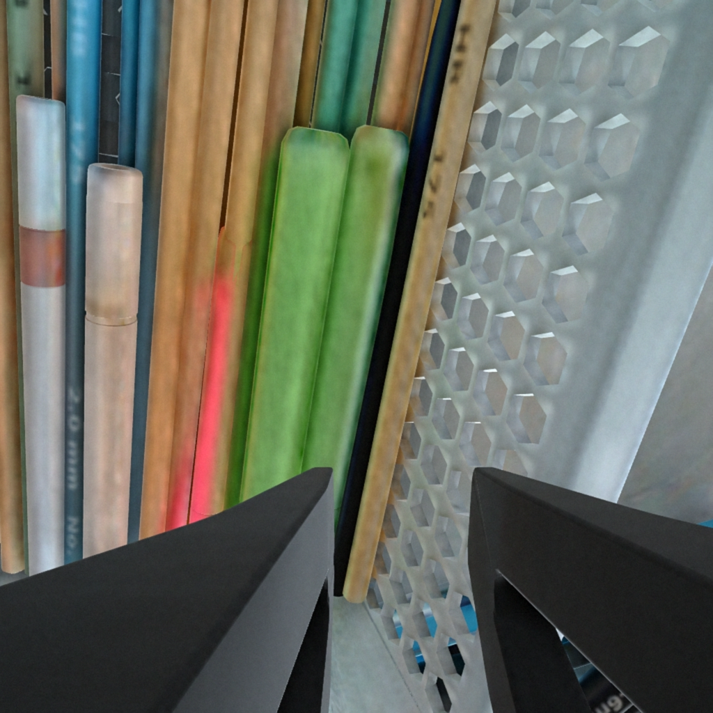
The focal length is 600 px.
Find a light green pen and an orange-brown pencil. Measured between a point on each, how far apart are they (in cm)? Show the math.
Light green pen: pixel (316, 212), depth ≈ 14.3 cm
Orange-brown pencil: pixel (171, 252), depth ≈ 14.6 cm
Difference across the image ≈ 3.6 cm
Depth difference = 14.6 - 14.3 = 0.3 cm
Total distance = √(difference across the image² + depth difference²) = √(3.6² + 0.3²) = 3.6 cm
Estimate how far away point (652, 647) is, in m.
0.034
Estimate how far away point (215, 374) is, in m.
0.160
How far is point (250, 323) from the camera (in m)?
0.157
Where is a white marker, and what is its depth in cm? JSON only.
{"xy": [44, 318], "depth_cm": 14.4}
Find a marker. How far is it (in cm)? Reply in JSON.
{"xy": [104, 262], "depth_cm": 13.9}
